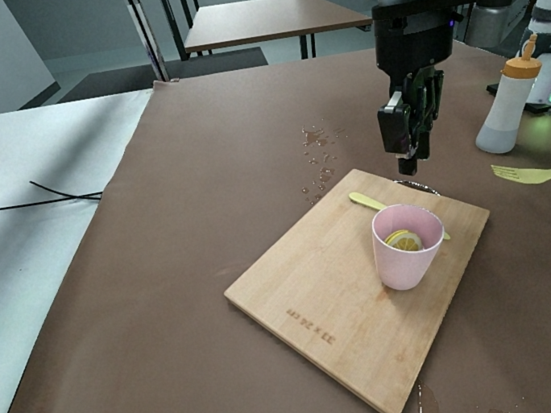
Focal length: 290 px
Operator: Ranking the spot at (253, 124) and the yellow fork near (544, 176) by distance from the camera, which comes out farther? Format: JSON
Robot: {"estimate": "spot at (253, 124)"}
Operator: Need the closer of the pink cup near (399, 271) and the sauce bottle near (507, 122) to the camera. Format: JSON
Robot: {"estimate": "pink cup"}
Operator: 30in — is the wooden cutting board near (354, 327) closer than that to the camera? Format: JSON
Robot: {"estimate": true}
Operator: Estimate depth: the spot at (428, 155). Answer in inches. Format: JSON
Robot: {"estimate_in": 14.5}
